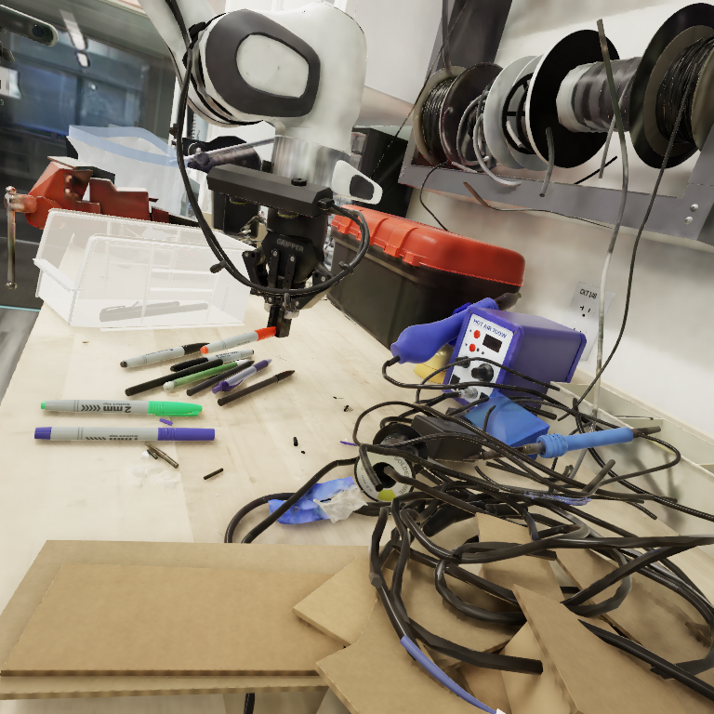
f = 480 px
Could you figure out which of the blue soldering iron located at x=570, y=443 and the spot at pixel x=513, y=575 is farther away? The blue soldering iron located at x=570, y=443.
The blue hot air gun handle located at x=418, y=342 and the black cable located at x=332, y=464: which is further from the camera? The blue hot air gun handle.
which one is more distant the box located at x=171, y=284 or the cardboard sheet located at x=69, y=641 The box.
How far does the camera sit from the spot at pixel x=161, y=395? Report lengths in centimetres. ~50.4 cm.
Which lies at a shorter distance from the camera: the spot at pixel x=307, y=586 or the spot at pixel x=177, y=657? The spot at pixel x=177, y=657.
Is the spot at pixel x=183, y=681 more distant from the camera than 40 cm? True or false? False.
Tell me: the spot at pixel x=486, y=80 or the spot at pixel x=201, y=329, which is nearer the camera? The spot at pixel x=201, y=329.
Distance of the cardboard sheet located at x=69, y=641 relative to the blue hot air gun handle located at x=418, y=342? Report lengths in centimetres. ~54.0 cm.
